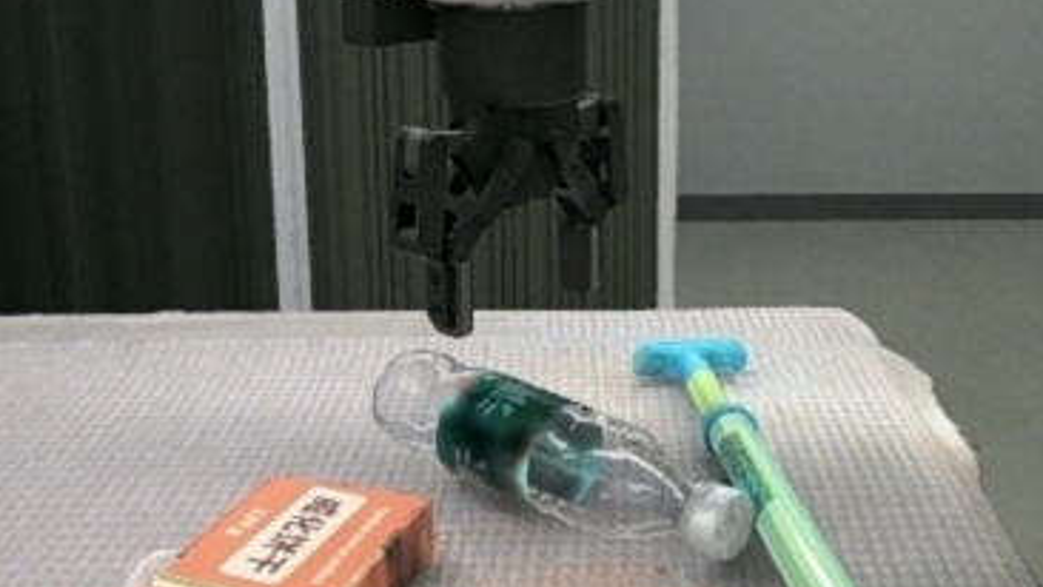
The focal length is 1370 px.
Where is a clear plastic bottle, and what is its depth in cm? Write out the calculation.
Pixel: (582, 465)
Edges: (512, 498), (554, 393)
Size in the image = √((554 - 512)² + (498 - 393)²) = 113 px
Real size ≈ 5.7 cm
Distance from the camera = focal length · real size / size in the image = 1370 · 5.7 / 113 = 69.1 cm
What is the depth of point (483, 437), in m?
0.699
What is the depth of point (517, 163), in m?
0.663
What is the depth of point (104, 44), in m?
1.465
